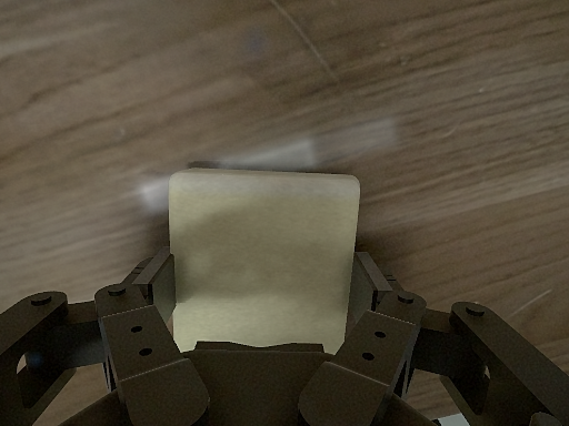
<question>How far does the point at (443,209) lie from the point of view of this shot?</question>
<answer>I'd say 15.2cm.</answer>
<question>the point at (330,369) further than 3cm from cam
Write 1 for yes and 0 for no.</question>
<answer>1</answer>
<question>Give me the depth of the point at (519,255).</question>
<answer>The depth is 15.9cm.</answer>
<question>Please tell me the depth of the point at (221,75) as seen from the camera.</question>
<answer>About 13.5cm from the camera.</answer>
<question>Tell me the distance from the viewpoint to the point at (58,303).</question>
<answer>About 9.7cm from the camera.</answer>
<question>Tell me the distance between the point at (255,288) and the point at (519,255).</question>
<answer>Estimated: 12.0cm.</answer>
